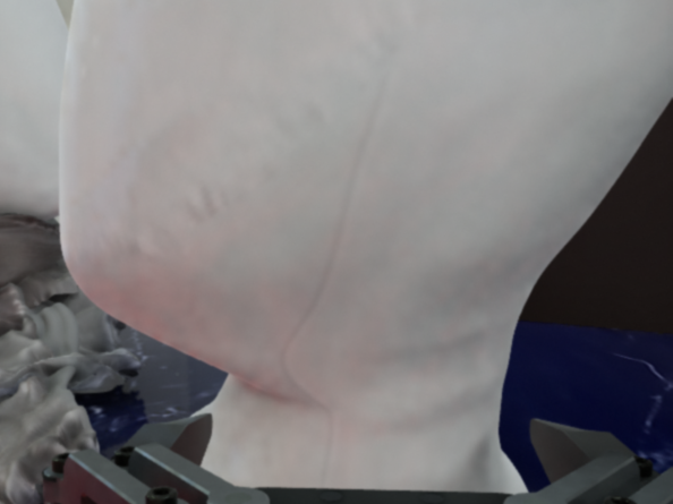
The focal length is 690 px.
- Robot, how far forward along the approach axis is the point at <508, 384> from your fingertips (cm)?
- 17.0 cm ahead.
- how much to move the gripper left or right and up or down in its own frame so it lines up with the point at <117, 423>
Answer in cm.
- Aligning the claw with the point at <117, 423> in the gripper frame takes 12.9 cm left and 4.7 cm down.
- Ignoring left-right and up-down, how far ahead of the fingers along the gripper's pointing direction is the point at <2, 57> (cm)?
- Estimated 13.7 cm.
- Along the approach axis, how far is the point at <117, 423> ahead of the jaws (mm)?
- 122 mm.
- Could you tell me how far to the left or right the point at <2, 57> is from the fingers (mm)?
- 192 mm left or so.
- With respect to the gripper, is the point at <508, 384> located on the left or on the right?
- Looks like right.
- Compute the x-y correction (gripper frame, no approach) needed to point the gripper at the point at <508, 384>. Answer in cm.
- Move the gripper 8.6 cm right and 3.7 cm down.
